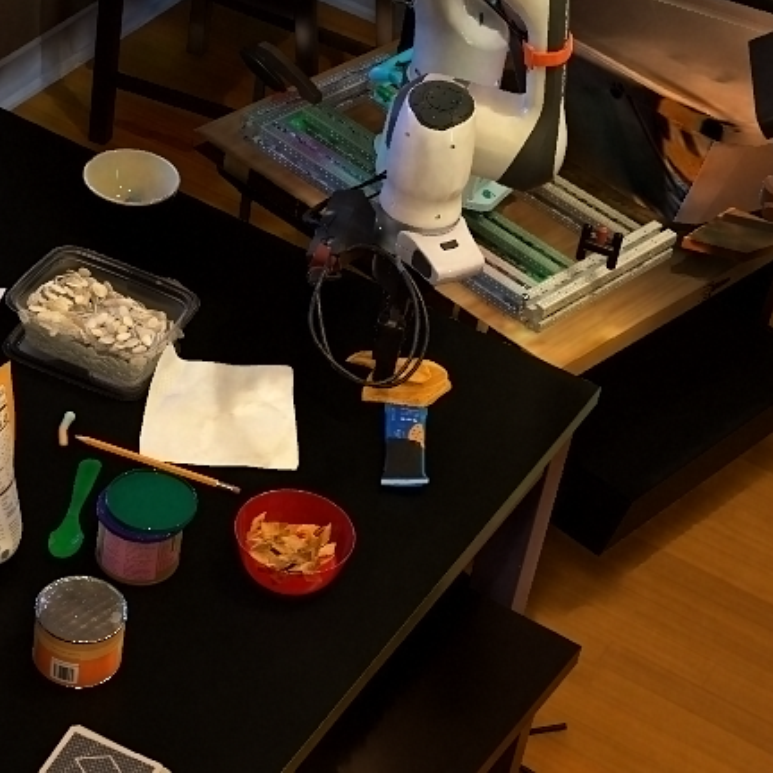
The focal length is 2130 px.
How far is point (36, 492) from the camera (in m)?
2.158
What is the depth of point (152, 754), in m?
1.903
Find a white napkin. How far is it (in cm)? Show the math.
Pixel: (210, 432)
Edge pixels: (146, 398), (295, 423)
Size in pixels = √((295 − 146)² + (423 − 398)²) = 151 px
True size ≈ 16.1 cm
Distance from the camera = focal length × true size / size in pixels = 2130 × 16.1 / 151 = 227.1 cm
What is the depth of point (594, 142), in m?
2.737
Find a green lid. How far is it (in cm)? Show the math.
Pixel: (158, 501)
Edge pixels: (106, 501), (196, 501)
Size in pixels = 196 − 106 = 90 px
True size ≈ 8.8 cm
Distance from the camera = focal length × true size / size in pixels = 2130 × 8.8 / 90 = 208.3 cm
